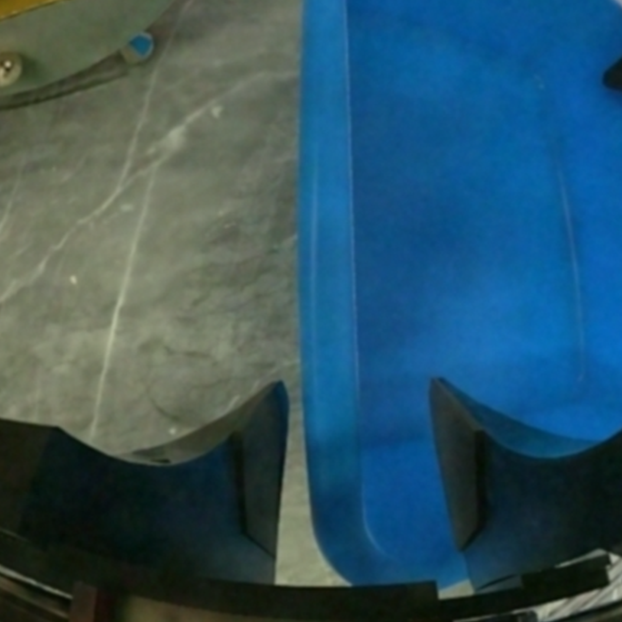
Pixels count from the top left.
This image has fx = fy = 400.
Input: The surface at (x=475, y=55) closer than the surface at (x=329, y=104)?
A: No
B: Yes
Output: A
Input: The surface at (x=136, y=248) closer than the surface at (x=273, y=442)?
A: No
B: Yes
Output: A
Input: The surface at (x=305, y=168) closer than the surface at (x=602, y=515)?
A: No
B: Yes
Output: A
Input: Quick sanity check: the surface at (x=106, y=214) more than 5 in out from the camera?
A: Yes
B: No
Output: A
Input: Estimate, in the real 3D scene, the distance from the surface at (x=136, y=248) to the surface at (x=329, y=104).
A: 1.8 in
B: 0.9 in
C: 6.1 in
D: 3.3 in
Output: C
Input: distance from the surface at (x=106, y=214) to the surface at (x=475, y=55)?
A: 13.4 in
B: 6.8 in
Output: A
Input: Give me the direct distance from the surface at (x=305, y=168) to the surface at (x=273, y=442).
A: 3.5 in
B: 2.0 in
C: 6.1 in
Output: A
